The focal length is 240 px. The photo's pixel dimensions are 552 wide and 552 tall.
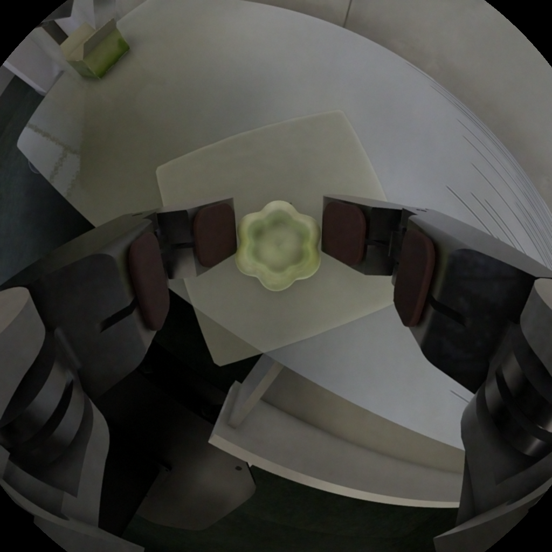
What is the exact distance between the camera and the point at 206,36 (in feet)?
0.53

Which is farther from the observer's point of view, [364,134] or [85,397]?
[364,134]

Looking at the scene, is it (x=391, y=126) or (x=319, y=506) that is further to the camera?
(x=319, y=506)

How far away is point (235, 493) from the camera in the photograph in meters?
0.35

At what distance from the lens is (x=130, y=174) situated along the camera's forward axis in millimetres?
163

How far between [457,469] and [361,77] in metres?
0.78

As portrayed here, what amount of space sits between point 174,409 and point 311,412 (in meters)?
0.23

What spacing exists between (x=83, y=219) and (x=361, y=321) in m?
0.86

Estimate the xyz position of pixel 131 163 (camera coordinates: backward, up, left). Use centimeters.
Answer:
(-16.3, 9.7, 12.5)

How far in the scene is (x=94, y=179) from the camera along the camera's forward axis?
0.16 m

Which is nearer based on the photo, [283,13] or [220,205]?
[220,205]

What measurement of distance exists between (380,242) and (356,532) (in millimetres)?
1383

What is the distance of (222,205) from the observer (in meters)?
0.12

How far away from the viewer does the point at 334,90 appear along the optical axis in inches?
6.38

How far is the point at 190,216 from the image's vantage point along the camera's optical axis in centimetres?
9.9

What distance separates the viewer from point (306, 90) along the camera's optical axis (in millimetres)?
162

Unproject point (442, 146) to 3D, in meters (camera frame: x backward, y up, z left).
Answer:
(-0.162, 0.121, -0.156)
